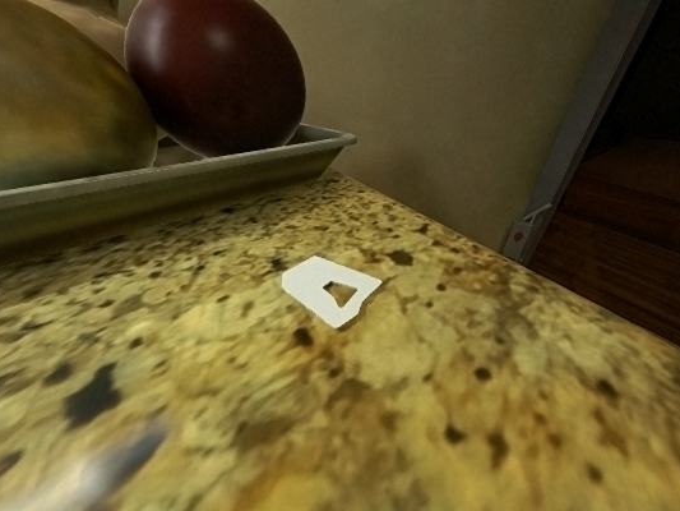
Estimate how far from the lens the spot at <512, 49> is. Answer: 23.4 in
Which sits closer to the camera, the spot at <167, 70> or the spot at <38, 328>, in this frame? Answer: The spot at <38, 328>
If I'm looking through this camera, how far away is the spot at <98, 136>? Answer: 4.4 in
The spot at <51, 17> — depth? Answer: 4.2 in
